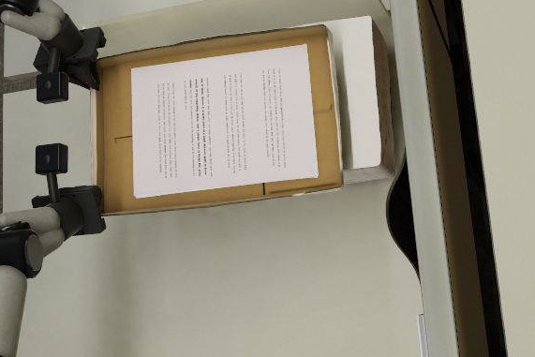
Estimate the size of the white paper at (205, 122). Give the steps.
Actual size: about 29.9 cm
Endpoints: (132, 131), (312, 110)
Size in pixels = sqrt((312 - 132)^2 + (131 - 110)^2) = 181 px
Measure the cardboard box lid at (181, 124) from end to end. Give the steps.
Actual size: about 40.7 cm
Endpoints: (90, 136), (339, 106)
Size in pixels = sqrt((339 - 90)^2 + (136 - 106)^2) = 251 px
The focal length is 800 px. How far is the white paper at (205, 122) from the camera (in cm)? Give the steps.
Distance = focal length * actual size / size in pixels = 800 * 29.9 / 181 = 132.2 cm
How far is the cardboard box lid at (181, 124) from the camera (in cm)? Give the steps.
Distance = focal length * actual size / size in pixels = 800 * 40.7 / 251 = 129.7 cm
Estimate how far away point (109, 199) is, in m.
1.275
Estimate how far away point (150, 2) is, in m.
1.558
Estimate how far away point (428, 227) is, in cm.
107.7
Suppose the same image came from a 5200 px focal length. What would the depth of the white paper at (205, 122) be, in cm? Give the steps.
Distance = focal length * actual size / size in pixels = 5200 * 29.9 / 181 = 859.0 cm
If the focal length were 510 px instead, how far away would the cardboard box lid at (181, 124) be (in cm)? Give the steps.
Distance = focal length * actual size / size in pixels = 510 * 40.7 / 251 = 82.7 cm
